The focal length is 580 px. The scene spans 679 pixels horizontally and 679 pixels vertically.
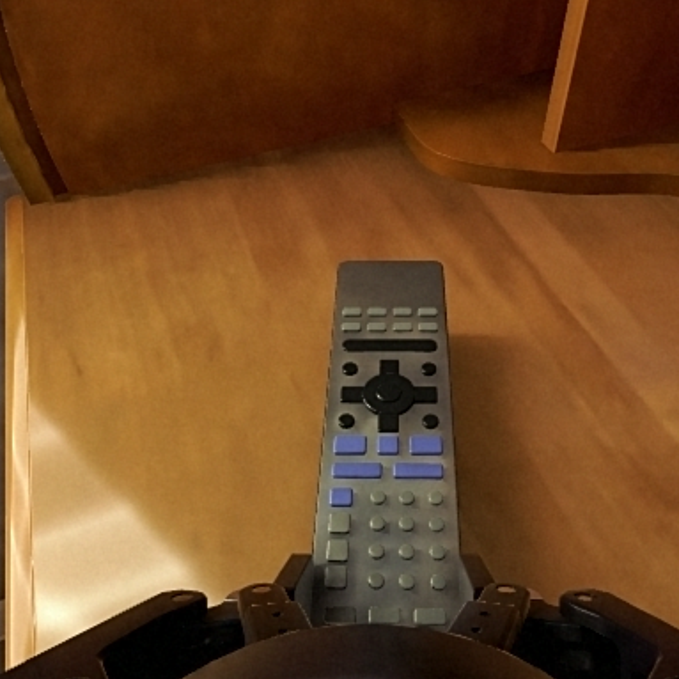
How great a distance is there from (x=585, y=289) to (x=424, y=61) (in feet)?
0.733

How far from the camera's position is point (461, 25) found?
0.442 m

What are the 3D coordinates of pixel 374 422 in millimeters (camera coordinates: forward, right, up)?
(224, 14, -33)

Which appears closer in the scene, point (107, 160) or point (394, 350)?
point (394, 350)

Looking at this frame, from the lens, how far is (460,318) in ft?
1.064

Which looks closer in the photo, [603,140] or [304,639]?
[304,639]

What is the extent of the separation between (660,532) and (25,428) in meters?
0.304

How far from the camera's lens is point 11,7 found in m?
0.364

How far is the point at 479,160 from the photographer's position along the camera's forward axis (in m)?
0.402

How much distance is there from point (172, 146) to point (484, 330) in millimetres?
260

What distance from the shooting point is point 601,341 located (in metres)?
0.303

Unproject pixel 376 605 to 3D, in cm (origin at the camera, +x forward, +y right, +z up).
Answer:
(17.7, 1.2, -8.6)

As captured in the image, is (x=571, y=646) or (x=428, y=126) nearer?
(x=571, y=646)

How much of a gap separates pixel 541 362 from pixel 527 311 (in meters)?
0.038

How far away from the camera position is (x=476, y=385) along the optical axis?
290 millimetres

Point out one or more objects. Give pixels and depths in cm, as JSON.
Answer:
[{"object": "remote control", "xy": [406, 511], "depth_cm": 19.7}]

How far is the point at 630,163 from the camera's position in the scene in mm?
385

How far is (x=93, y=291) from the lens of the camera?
0.367 meters
